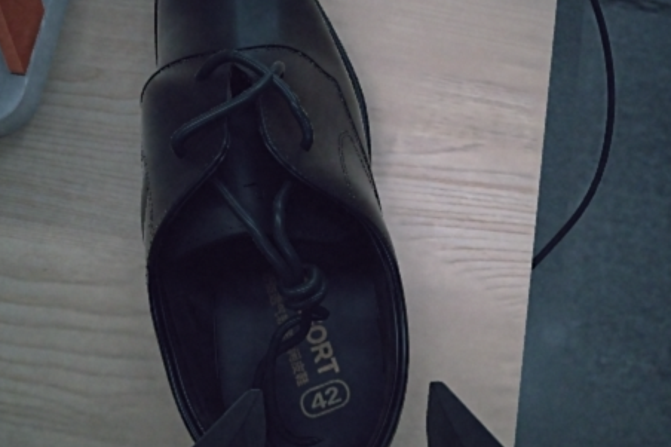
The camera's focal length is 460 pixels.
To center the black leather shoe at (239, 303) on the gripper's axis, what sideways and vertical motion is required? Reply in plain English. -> You'd move 1.9 in left and 1.0 in down.
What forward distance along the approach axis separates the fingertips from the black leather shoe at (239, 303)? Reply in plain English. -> Close to 3.3 in.
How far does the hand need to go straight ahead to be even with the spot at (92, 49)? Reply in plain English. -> About 7.4 in, forward only.
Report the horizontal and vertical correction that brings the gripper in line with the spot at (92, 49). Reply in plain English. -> That's 5.5 in left and 2.7 in up.
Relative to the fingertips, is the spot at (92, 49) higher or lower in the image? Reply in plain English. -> In the image, the spot at (92, 49) appears higher than the fingertips.
